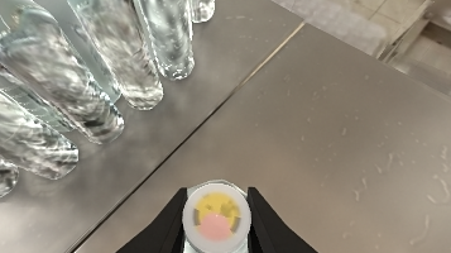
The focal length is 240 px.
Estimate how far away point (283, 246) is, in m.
0.066
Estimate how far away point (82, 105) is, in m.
0.283
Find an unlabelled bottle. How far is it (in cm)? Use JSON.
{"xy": [58, 82], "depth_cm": 24.1}
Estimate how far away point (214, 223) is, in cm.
9.6
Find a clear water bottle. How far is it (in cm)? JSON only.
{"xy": [166, 27], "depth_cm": 31.9}
